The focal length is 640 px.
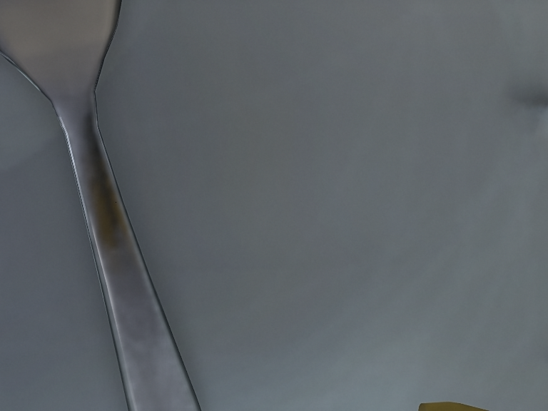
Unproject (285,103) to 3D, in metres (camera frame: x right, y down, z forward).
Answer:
(0.002, -0.021, 0.130)

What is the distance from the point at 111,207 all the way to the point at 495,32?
8.8cm

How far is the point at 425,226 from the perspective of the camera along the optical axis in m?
0.145

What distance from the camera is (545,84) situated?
142mm

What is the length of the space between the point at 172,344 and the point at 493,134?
0.275ft

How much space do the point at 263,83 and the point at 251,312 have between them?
5.0 cm

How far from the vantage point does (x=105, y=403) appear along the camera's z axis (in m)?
0.138

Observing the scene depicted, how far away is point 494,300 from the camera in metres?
0.152

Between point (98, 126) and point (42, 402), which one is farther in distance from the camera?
point (42, 402)

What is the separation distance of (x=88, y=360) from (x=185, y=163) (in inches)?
1.84

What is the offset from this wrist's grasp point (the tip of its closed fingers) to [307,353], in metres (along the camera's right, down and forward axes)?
(0.006, 0.001, 0.055)

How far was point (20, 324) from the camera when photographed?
5.07 inches

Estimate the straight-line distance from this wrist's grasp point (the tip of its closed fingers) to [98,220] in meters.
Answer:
0.051

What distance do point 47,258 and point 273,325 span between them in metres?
0.050

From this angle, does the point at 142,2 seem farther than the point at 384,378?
No

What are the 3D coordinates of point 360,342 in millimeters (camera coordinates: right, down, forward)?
(20, 32, 148)

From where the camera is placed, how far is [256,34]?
0.125 meters

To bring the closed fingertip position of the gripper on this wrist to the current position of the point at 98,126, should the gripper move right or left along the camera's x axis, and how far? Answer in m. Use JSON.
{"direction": "left", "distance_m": 0.033}

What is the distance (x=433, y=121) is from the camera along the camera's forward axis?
0.138m

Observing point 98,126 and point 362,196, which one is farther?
point 362,196

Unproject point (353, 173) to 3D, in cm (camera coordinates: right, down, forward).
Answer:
(1.7, -0.7, 13.7)

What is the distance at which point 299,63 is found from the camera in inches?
5.05

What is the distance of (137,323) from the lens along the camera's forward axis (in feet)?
0.414

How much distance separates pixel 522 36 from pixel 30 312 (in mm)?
119
